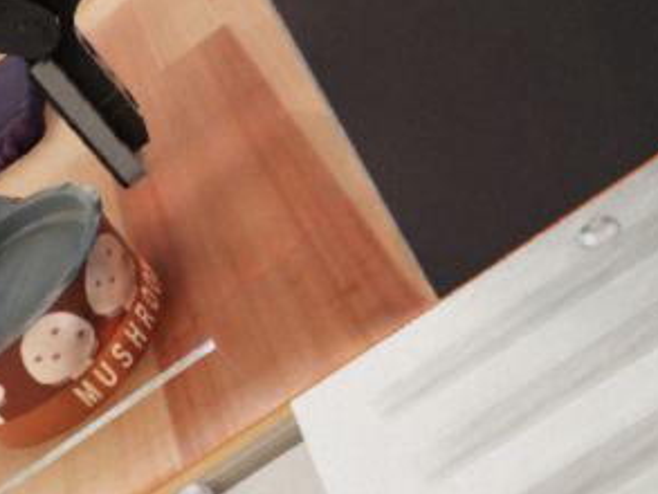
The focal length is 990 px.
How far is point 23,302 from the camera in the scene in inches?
9.31

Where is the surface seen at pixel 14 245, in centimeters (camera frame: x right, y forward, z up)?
(-8.5, 26.3, 0.0)

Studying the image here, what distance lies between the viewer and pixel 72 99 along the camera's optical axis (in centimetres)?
21.8

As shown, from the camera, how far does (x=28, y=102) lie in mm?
391

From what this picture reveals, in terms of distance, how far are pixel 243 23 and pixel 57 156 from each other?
0.084 metres

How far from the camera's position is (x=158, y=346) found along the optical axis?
0.239 meters

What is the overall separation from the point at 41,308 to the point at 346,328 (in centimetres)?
6.8

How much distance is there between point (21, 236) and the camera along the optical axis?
0.264m

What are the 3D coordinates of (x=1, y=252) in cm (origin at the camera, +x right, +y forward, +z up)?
(-9.0, 26.4, -0.1)

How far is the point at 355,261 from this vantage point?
0.222 metres

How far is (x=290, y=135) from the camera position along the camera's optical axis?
0.278 m

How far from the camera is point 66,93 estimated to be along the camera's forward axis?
0.217 m

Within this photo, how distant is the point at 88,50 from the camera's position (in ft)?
0.724

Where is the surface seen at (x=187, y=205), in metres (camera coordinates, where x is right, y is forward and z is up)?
(-0.040, 0.282, 0.012)
